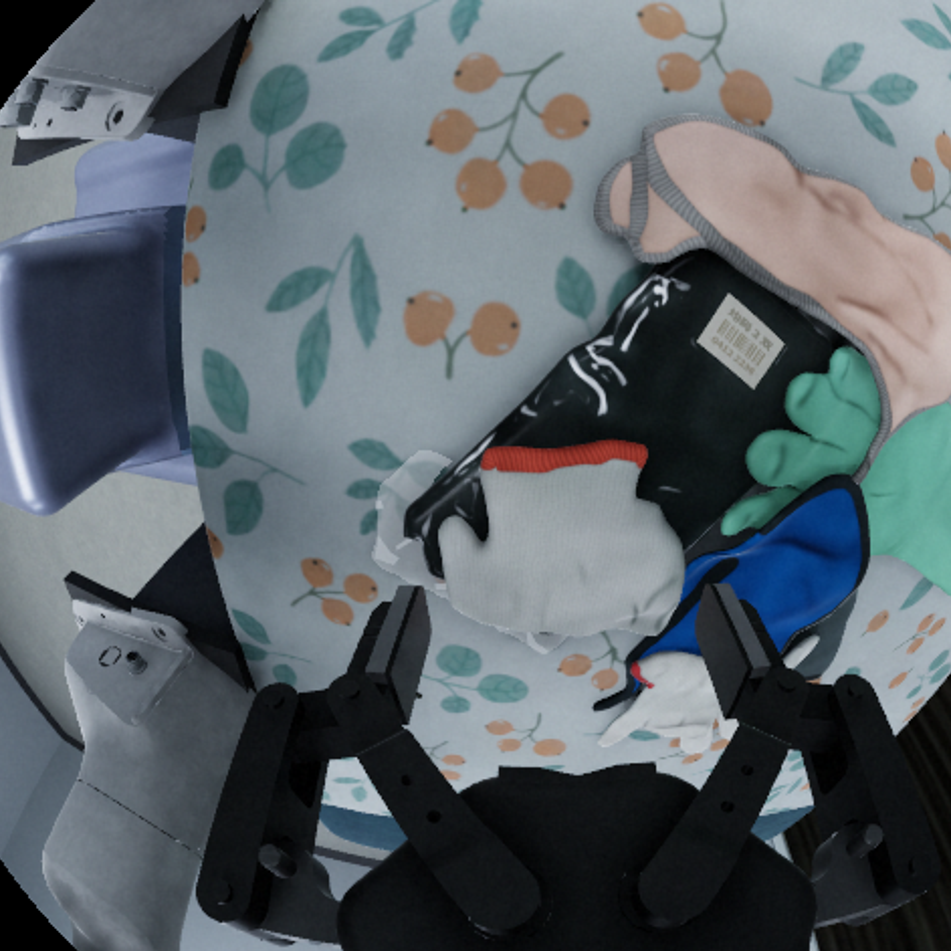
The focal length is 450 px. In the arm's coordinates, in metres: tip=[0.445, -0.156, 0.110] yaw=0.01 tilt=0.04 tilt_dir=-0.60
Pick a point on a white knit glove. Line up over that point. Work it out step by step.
White knit glove: pixel (582, 523)
Spot straight below the gripper: (555, 506)
Offset right in the image ~ 0.012 m
Offset up in the image ~ -0.010 m
Image right, in the arm's axes = (cos(yaw), sin(yaw)) = (cos(0.01), sin(0.01)) = (1.000, 0.010)
Image up, in the arm's axes = (-sin(yaw), cos(yaw)) = (-0.010, 1.000)
Move = offset right * image right + offset up * image up = 0.012 * (1.000, 0.010) + (-0.010) * (-0.010, 1.000) = (0.012, -0.010) m
Target = tip + move = (0.445, -0.156) + (0.012, -0.010) = (0.457, -0.166) m
Distance to move = sqrt(0.012**2 + (-0.010)**2) = 0.016 m
Lined up before moving (within 0.02 m)? 0.016 < 0.02, so yes
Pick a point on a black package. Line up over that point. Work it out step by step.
Black package: pixel (675, 394)
Spot straight below the gripper: (555, 506)
Offset right in the image ~ 0.050 m
Offset up in the image ~ 0.045 m
Image right, in the arm's axes = (cos(yaw), sin(yaw)) = (cos(0.01), sin(0.01)) = (1.000, 0.010)
Image up, in the arm's axes = (-sin(yaw), cos(yaw)) = (-0.010, 1.000)
Move = offset right * image right + offset up * image up = 0.050 * (1.000, 0.010) + 0.045 * (-0.010, 1.000) = (0.050, 0.045) m
Target = tip + move = (0.445, -0.156) + (0.050, 0.045) = (0.495, -0.111) m
Distance to move = sqrt(0.050**2 + 0.045**2) = 0.067 m
Lined up before moving (within 0.02 m)? 0.067 >= 0.02, so no
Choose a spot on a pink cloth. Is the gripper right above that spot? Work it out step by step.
Pink cloth: pixel (744, 200)
Spot straight below the gripper: (555, 506)
Offset right in the image ~ 0.077 m
Offset up in the image ~ 0.131 m
Image right, in the arm's axes = (cos(yaw), sin(yaw)) = (cos(0.01), sin(0.01)) = (1.000, 0.010)
Image up, in the arm's axes = (-sin(yaw), cos(yaw)) = (-0.010, 1.000)
Move = offset right * image right + offset up * image up = 0.077 * (1.000, 0.010) + 0.131 * (-0.010, 1.000) = (0.076, 0.132) m
Target = tip + move = (0.445, -0.156) + (0.076, 0.132) = (0.521, -0.024) m
Distance to move = sqrt(0.076**2 + 0.132**2) = 0.152 m
Lined up (within 0.02 m)? 0.152 >= 0.02, so no
